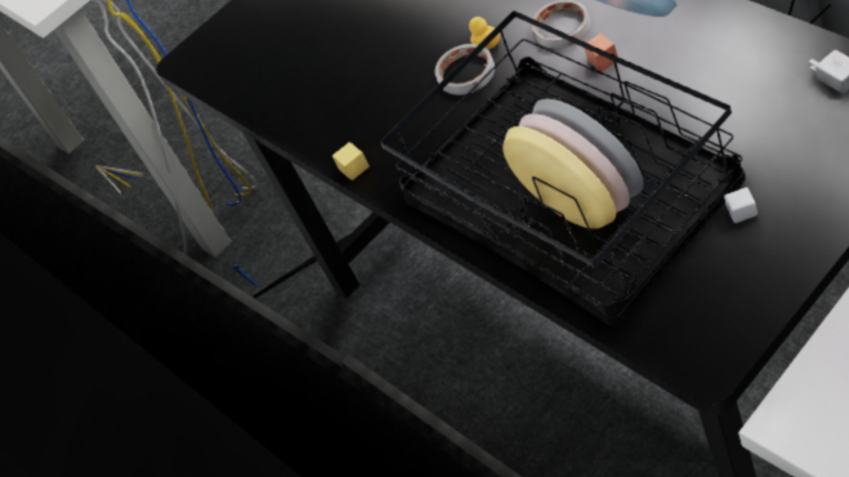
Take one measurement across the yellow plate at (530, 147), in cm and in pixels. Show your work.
Real size ≈ 17.9 cm
Opposite edges: (505, 138), (614, 220)
Size in the image = sqrt((614 - 505)^2 + (220 - 138)^2) = 136 px
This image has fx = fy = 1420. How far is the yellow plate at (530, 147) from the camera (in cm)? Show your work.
Depth = focal length * real size / size in the image = 1420 * 17.9 / 136 = 186.9 cm
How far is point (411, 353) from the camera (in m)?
2.706
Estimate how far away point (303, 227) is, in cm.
268.2
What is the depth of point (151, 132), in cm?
274.6
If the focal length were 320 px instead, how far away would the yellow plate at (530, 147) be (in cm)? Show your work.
Depth = focal length * real size / size in the image = 320 * 17.9 / 136 = 42.1 cm
